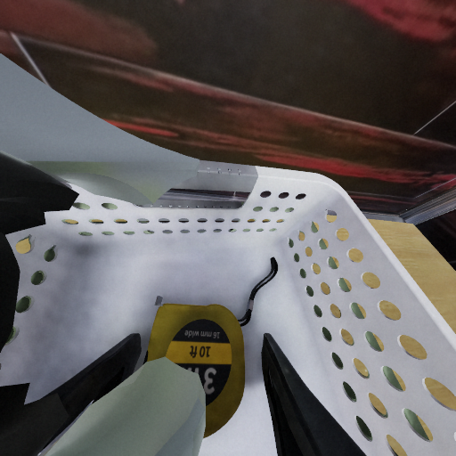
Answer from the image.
What's the sideways correction so the jaws line up with the surface at (294, 113)? Use millimeters.
Roughly 99mm to the right for the surface at (294, 113).
Using the camera on the wrist, should the hand be nudged up or down to point right at the surface at (232, 32)?
Shift up, then it points at the surface at (232, 32).
How far are the fingers' ends from the surface at (397, 118)? Use millimeters.
I'd put it at 334mm.
How much approach distance remains between the fingertips and the surface at (232, 32)? Use millimeters.
82mm or so.
